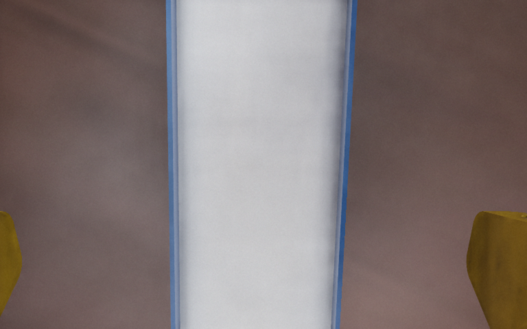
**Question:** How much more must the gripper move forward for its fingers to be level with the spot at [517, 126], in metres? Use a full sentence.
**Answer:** Depth-wise, along the approach, the spot at [517, 126] lies in front of the fingers by 0.17m.

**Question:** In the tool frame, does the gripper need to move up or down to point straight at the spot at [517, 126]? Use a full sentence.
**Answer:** To aim directly at the spot at [517, 126], the end effector must shift, in its own frame, down.

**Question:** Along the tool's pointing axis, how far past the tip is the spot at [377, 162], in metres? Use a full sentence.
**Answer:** To be level with the spot at [377, 162], the gripper must still advance 0.16m.

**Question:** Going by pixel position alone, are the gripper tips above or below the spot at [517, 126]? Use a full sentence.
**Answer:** In the image, the gripper tips are below the spot at [517, 126].

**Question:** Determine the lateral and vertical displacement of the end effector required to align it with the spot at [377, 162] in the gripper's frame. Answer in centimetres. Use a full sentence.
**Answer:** The sideways and vertical offset from the gripper's axis to the spot at [377, 162] is 7cm to the right and 5cm down.

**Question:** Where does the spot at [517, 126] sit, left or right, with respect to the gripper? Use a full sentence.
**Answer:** To bring the tool in line with the spot at [517, 126], nudge it right.

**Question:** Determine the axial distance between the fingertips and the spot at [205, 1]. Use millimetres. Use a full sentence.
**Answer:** Ignoring sideways offset, the spot at [205, 1] is ahead of the fingertips along the gripper's pointing direction by 25mm.

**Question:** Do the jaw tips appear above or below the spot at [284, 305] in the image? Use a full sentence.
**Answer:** The jaw tips appear above the spot at [284, 305] in the image.

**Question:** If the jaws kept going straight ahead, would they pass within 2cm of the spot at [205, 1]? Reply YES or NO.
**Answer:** NO

